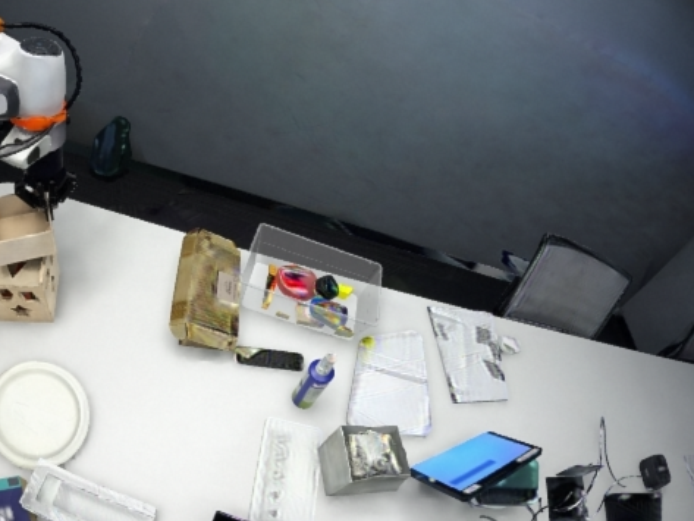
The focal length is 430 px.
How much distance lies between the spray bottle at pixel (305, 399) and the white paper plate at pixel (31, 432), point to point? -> About 554 mm
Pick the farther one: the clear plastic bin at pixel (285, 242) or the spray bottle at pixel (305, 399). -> The clear plastic bin
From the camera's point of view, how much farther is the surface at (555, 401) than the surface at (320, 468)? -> About 348 mm
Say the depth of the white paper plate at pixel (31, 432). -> About 609 mm
